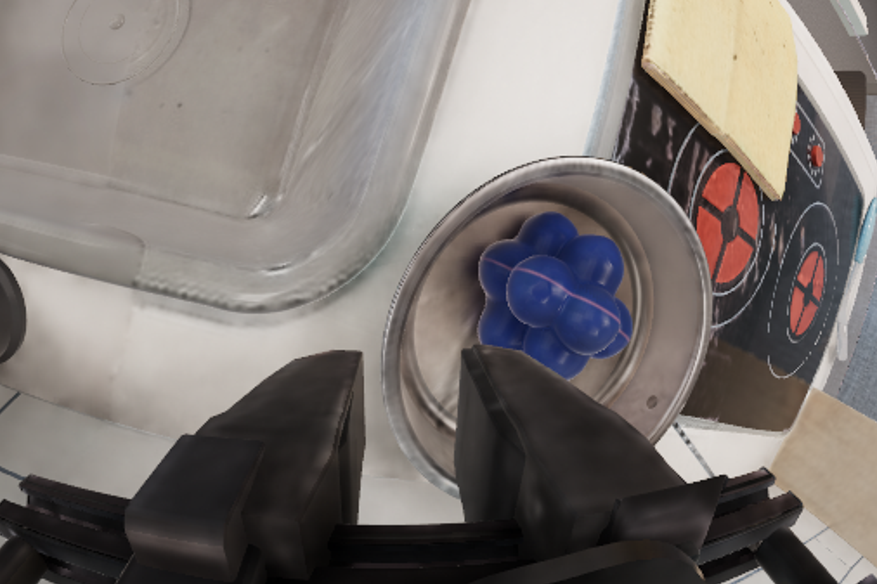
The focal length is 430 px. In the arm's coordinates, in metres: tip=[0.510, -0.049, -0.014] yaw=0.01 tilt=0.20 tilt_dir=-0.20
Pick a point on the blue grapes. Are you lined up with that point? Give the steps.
Blue grapes: at (555, 297)
Where the gripper would land: (385, 361)
Offset right in the picture: about 0.038 m
Offset up in the picture: about 0.014 m
Picture right, in the arm's axes = (cos(yaw), sin(yaw)) = (cos(0.01), sin(0.01)) = (1.000, 0.010)
Picture up, in the arm's axes = (-sin(yaw), cos(yaw)) = (-0.010, 1.000)
Move = offset right * picture right + offset up * picture up = 0.038 * (1.000, 0.010) + 0.014 * (-0.010, 1.000) = (0.038, 0.014) m
Goal = tip + move = (0.510, -0.049) + (0.038, 0.014) = (0.548, -0.035) m
Distance to move = sqrt(0.038^2 + 0.014^2) = 0.040 m
Lined up (within 0.02 m)? 0.040 >= 0.02, so no
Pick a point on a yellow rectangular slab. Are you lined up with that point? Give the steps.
Yellow rectangular slab: at (749, 77)
Where the gripper would land: (385, 361)
Offset right in the picture: about 0.153 m
Offset up in the picture: about 0.094 m
Picture right, in the arm's axes = (cos(yaw), sin(yaw)) = (cos(0.01), sin(0.01)) = (1.000, 0.010)
Picture up, in the arm's axes = (-sin(yaw), cos(yaw)) = (-0.010, 1.000)
Move = offset right * picture right + offset up * picture up = 0.153 * (1.000, 0.010) + 0.094 * (-0.010, 1.000) = (0.152, 0.096) m
Goal = tip + move = (0.510, -0.049) + (0.152, 0.096) = (0.662, 0.047) m
Distance to move = sqrt(0.152^2 + 0.096^2) = 0.180 m
Lined up (within 0.02 m)? 0.180 >= 0.02, so no
